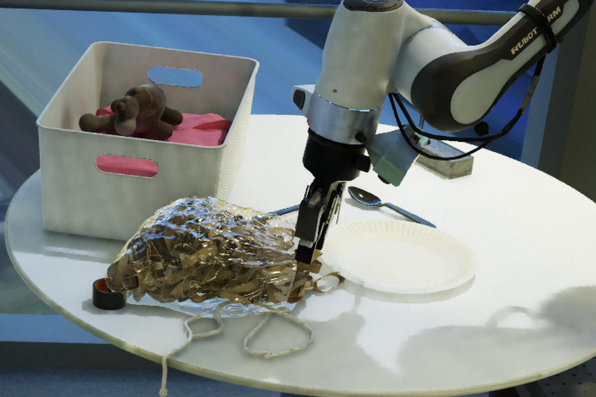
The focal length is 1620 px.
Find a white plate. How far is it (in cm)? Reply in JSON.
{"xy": [401, 263], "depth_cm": 225.7}
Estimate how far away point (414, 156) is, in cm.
200.6
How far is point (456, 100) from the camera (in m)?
1.901
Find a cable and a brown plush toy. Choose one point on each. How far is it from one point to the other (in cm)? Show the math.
Cable: at (161, 393), depth ≈ 199.7 cm
Brown plush toy: at (153, 109), depth ≈ 237.7 cm
Offset across the image ≈ 40.1 cm
Depth offset = 237.7 - 199.7 = 38.0 cm
Straight-line distance = √(offset across the image² + depth offset²) = √(40.1² + 38.0²) = 55.2 cm
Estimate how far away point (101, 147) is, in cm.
220.4
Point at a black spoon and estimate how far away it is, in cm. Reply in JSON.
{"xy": [369, 198], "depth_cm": 244.3}
